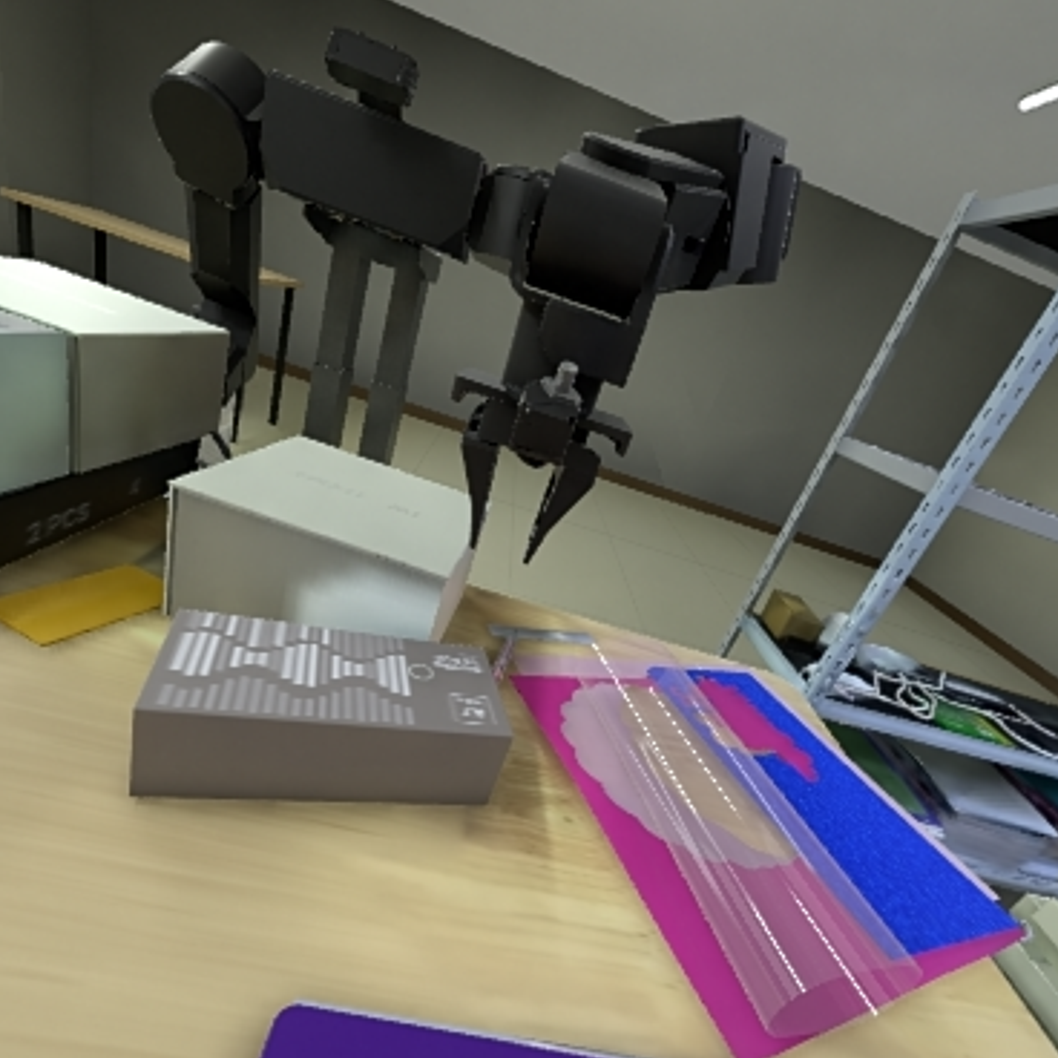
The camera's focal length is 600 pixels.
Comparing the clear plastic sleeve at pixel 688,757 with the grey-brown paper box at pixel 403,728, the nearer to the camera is the grey-brown paper box.
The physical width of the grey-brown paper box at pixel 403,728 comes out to 106 mm.
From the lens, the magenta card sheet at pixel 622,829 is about 387 mm away.
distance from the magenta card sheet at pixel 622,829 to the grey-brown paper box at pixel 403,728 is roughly 162 mm
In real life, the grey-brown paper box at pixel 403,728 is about 190 mm long.
